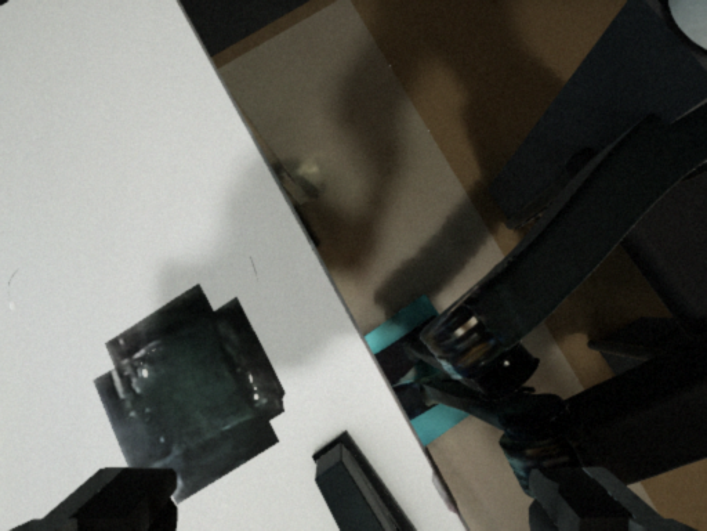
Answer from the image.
Q1. Give the depth of the black stapler at (334,476) relative to the camera. Give it in cm. Number only.
A1. 24.8

Q2. i need the depth for the spot at pixel (287,324)
Give it in cm. Number only.
A2. 30.3

Q3. Taking 16 centimeters as the threshold, is the spot at pixel (94,20) beyond it from the camera?
A3. Yes

Q4. How far from the camera would you say the spot at pixel (152,123) is? Give it in cm. Number only.
A4. 34.3

Q5. Measure how far the spot at pixel (166,266) and the black stapler at (334,476) are from each other. Give it in cm. Number only.
A5. 22.4

Q6. From this vantage point, how far off is the spot at pixel (206,282)? Give it in cm. Number only.
A6. 31.6

